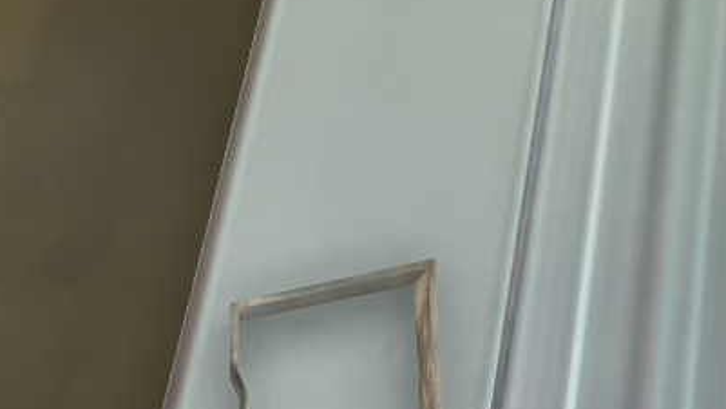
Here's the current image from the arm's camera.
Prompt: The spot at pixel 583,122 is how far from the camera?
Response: Estimated at 23cm.

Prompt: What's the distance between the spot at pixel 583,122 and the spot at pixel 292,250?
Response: Straight line: 8cm.

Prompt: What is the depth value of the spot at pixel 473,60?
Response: Approximately 23cm.

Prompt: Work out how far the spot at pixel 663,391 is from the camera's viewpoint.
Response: 21cm.

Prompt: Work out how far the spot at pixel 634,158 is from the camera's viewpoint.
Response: Estimated at 23cm.

